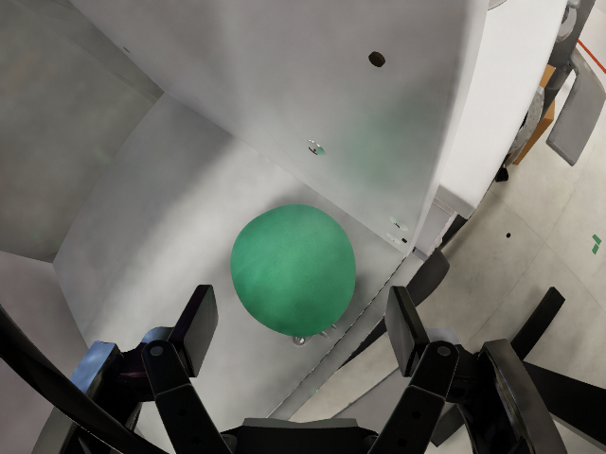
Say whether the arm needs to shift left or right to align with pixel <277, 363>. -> Left, I think.
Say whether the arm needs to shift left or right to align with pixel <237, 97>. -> Left, I think.
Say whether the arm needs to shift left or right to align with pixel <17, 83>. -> Left, I think.
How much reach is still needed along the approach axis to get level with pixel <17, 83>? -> It's 2.3 inches.
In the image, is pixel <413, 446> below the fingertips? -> Yes.
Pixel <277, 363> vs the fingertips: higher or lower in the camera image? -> Pixel <277, 363> is lower in the camera image.
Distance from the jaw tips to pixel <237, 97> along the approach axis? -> 0.4 inches more.
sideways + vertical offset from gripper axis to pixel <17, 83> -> It's 9.0 inches left and 5.3 inches up in the gripper's frame.
